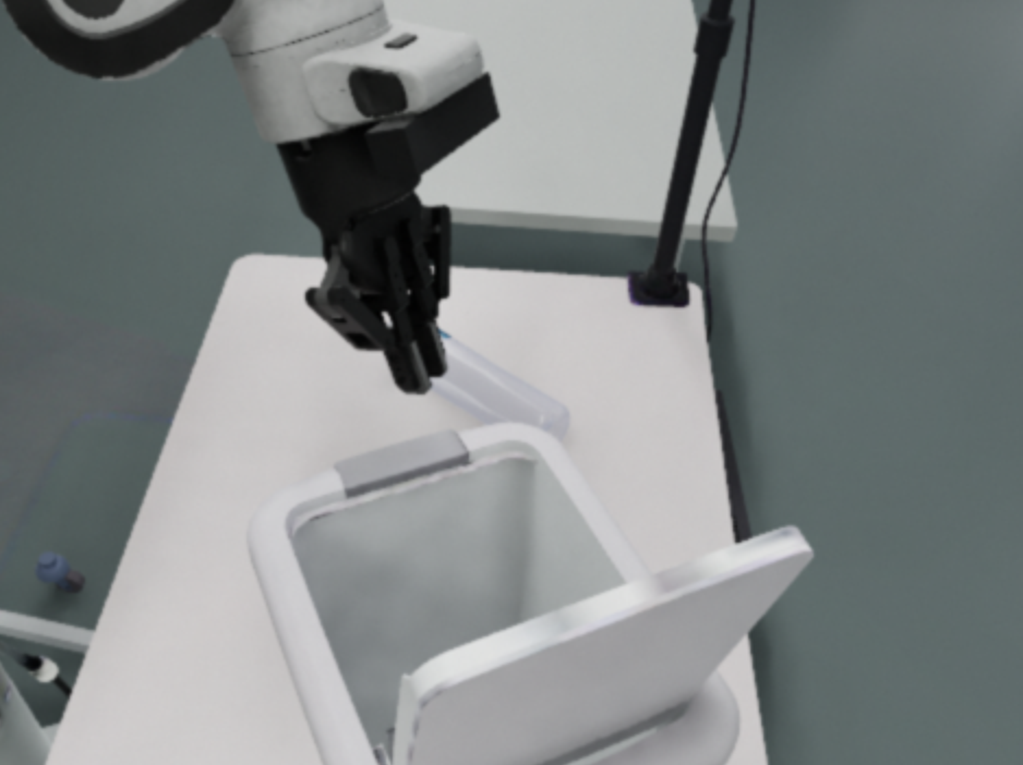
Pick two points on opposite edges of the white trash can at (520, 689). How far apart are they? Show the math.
Physical size ~ 21.5 cm
Opposite edges: (320, 758), (771, 604)
Size in the image = sqrt((771 - 320)**2 + (758 - 604)**2) = 477 px
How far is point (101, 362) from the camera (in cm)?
220.1
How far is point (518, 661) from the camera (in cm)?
29.9
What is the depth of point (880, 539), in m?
1.943
